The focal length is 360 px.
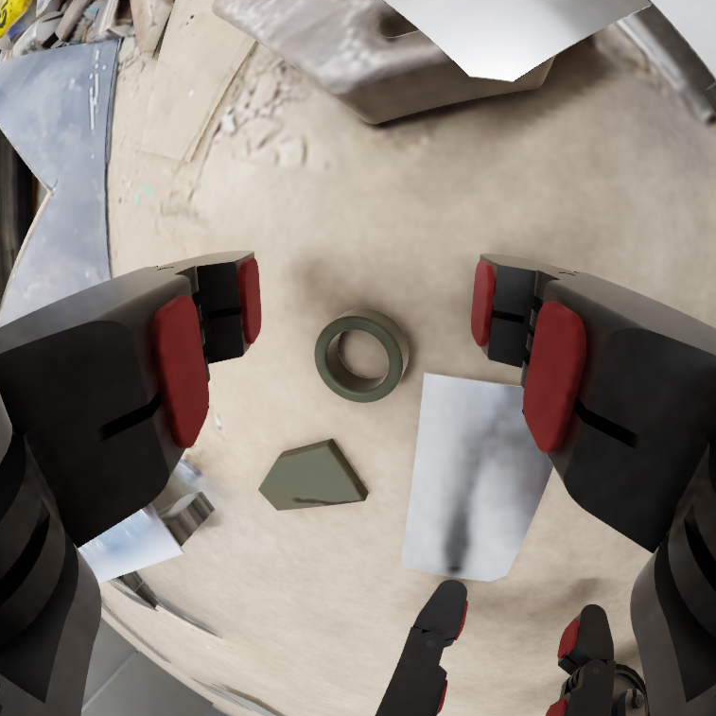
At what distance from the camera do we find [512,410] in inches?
8.21

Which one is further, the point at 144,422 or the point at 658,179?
the point at 658,179

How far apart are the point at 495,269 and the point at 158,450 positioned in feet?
0.407

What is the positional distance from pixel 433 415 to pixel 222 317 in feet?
0.489

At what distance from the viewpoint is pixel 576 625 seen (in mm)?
195

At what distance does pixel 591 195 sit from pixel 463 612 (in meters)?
0.296

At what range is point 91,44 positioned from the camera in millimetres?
180

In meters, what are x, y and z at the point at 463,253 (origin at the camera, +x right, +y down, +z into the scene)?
(0.058, -0.057, 0.189)

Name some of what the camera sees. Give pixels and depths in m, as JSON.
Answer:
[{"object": "olive-green five-sided block", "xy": [325, 469], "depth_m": 0.260}, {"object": "thin flat plate", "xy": [481, 434], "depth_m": 0.221}, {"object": "ring", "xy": [342, 385], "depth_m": 0.219}, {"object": "beige wooden strip", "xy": [150, 25], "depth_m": 0.165}]

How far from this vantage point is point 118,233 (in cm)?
26.3

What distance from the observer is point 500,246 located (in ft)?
0.594

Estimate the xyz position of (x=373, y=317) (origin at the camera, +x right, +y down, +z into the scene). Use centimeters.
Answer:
(0.8, -2.3, 20.2)

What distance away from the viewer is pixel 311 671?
0.504m

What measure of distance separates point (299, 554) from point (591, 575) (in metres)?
0.289

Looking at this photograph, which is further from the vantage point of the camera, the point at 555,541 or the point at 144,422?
the point at 555,541

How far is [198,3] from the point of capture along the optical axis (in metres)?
0.162

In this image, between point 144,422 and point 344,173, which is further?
point 344,173

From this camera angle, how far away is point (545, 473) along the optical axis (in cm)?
21.7
